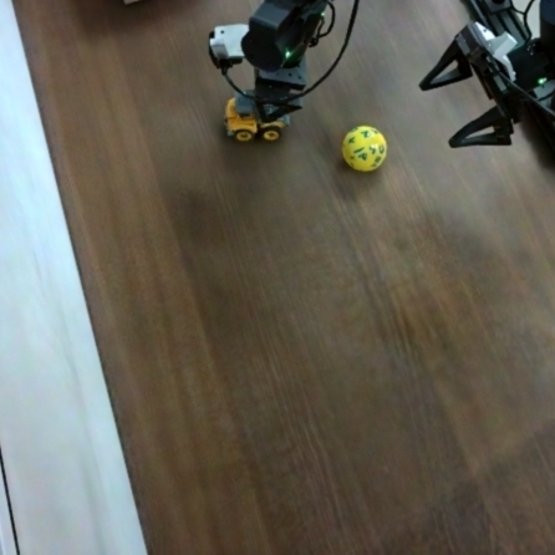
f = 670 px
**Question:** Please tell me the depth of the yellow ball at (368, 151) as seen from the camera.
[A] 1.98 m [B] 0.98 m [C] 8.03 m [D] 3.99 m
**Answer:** B

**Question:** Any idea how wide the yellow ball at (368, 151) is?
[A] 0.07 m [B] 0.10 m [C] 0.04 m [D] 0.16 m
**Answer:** A

